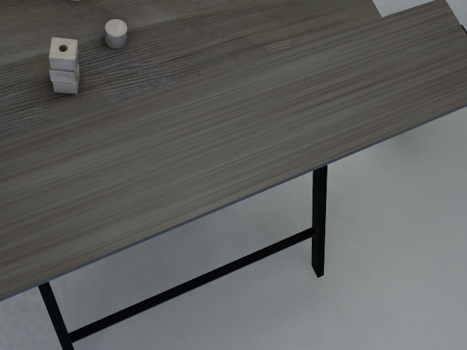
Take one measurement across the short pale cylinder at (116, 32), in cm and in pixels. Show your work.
Physical size ≈ 4.0 cm
Endpoints: (116, 19), (116, 48)
Size in pixels = 48 - 19 = 29 px
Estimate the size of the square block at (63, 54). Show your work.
Physical size ≈ 3.9 cm
Endpoints: (62, 70), (65, 38)
Size in pixels = √((65 - 62)² + (70 - 38)²) = 32 px
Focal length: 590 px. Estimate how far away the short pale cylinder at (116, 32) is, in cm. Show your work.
Distance = focal length · physical size / size in pixels = 590 · 4.0 / 29 = 81.4 cm
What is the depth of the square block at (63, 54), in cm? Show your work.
Distance = focal length · physical size / size in pixels = 590 · 3.9 / 32 = 71.9 cm
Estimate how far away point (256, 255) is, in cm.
136.2
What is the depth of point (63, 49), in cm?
71.7
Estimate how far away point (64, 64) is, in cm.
71.2
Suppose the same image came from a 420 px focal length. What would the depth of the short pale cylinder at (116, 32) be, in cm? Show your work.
Distance = focal length · physical size / size in pixels = 420 · 4.0 / 29 = 57.9 cm
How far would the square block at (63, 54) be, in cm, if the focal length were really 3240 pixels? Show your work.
Distance = focal length · physical size / size in pixels = 3240 · 3.9 / 32 = 394.9 cm
